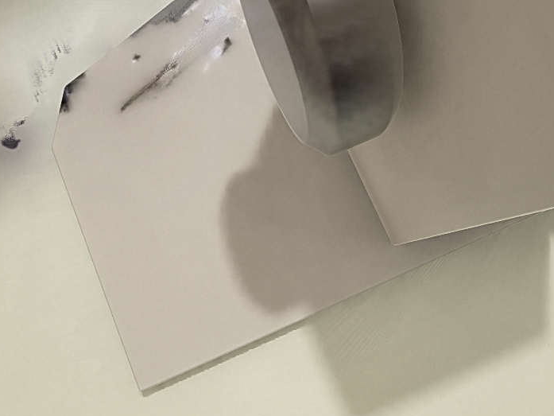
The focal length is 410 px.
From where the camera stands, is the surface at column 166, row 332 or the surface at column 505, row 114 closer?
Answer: The surface at column 505, row 114
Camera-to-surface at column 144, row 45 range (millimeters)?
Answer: 303 mm
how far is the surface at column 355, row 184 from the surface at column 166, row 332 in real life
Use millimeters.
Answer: 162 mm
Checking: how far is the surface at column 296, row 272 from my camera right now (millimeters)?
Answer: 275 mm
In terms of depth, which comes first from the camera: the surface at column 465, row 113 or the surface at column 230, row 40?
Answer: The surface at column 465, row 113
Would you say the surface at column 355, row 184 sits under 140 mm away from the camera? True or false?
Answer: False
